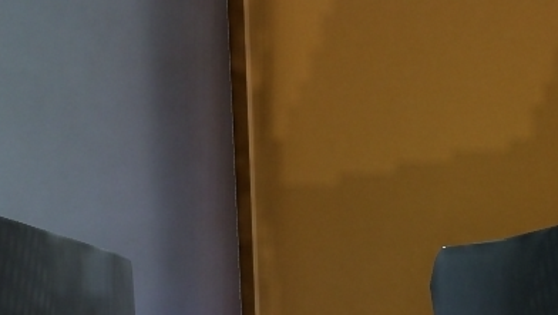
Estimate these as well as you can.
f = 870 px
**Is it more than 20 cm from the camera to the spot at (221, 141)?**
No

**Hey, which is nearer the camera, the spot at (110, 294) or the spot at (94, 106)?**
Of the spot at (110, 294) and the spot at (94, 106), nearest the camera position is the spot at (110, 294).

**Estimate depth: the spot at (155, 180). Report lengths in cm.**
In camera coordinates, the spot at (155, 180) has a depth of 14.5 cm.

